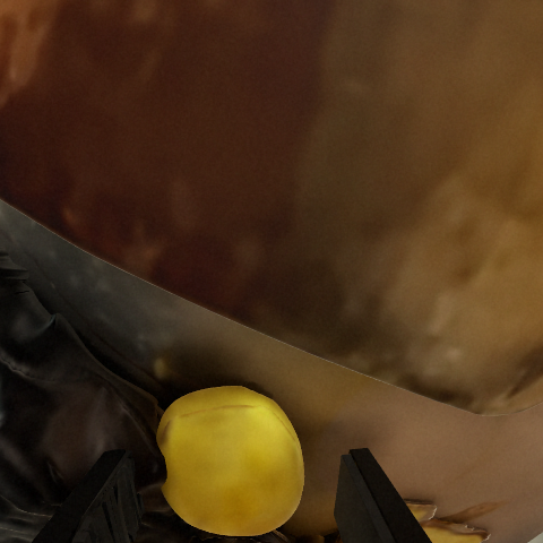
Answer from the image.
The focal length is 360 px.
TCP vertical move in camera frame for the spot at (189, 386):
up
the spot at (25, 256) sideways distance from gripper (centimetres):
left by 8.9
lateral correction for the spot at (189, 386) (centimetres):
left by 2.0
the spot at (25, 256) depth value (centimetres):
12.7
end effector to the spot at (189, 386) axial (centimetres):
3.5
